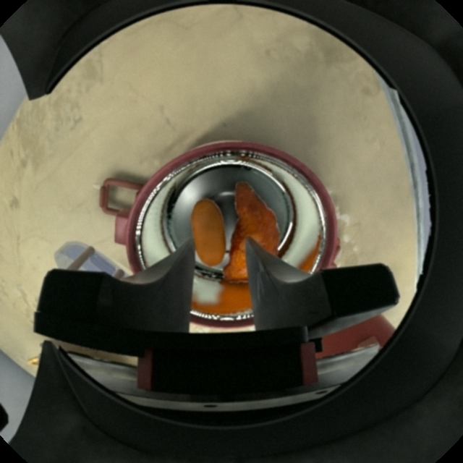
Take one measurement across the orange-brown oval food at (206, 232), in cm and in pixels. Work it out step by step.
True size: about 2.7 cm
Opposite edges: (193, 235), (224, 230)
Size in the image = sqrt((224 - 193)^2 + (235 - 230)^2) = 31 px
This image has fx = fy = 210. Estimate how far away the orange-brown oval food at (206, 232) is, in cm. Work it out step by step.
Depth = focal length * true size / size in the image = 210 * 2.7 / 31 = 18.3 cm
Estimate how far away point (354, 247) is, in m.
0.219
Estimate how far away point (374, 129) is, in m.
0.159
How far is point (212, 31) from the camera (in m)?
0.116
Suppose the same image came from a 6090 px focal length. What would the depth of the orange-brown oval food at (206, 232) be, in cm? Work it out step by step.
Depth = focal length * true size / size in the image = 6090 * 2.7 / 31 = 530.4 cm
